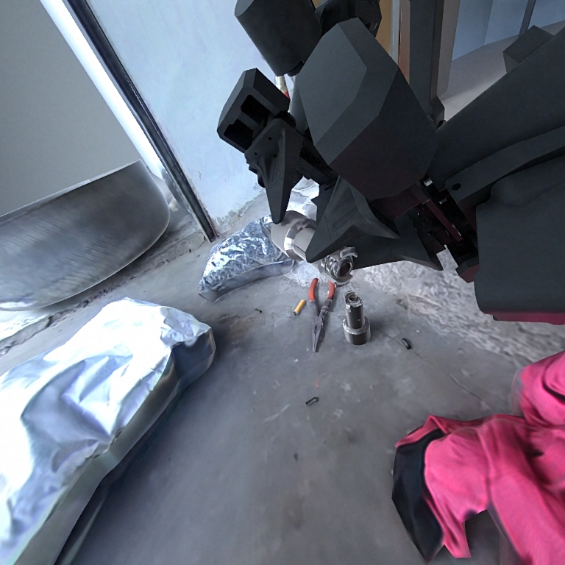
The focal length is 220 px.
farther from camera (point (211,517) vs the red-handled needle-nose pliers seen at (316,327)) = red-handled needle-nose pliers seen at (316,327)
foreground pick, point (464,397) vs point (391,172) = point (391,172)
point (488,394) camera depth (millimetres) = 247
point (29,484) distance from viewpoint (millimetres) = 218
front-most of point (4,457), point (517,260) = point (517,260)
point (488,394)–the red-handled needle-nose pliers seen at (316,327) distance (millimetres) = 223
